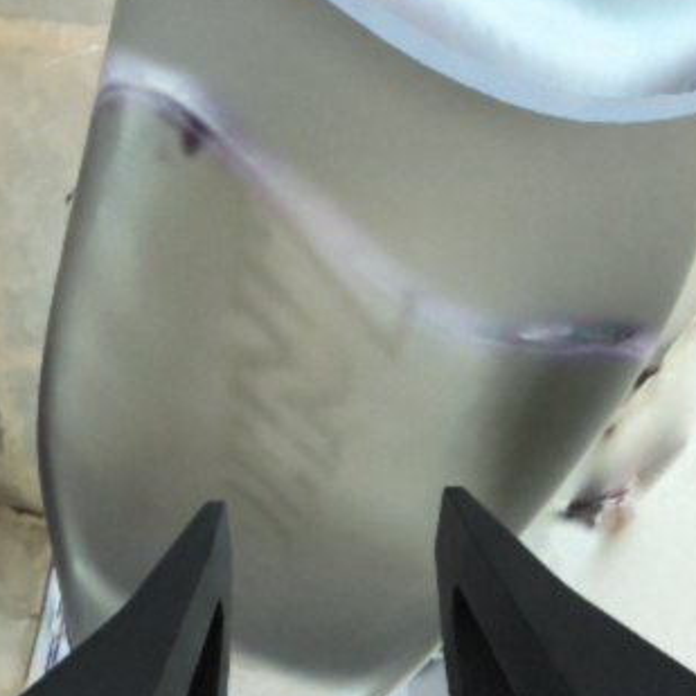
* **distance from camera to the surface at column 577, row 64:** 0.14 metres
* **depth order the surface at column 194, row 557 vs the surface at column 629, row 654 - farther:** the surface at column 194, row 557
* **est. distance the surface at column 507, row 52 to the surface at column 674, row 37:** 0.03 metres
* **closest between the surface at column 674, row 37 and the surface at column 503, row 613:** the surface at column 503, row 613
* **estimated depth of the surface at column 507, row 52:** 0.14 metres
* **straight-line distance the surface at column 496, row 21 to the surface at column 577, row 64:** 0.02 metres
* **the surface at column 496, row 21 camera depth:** 0.13 metres
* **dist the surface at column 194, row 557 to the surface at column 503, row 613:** 0.04 metres
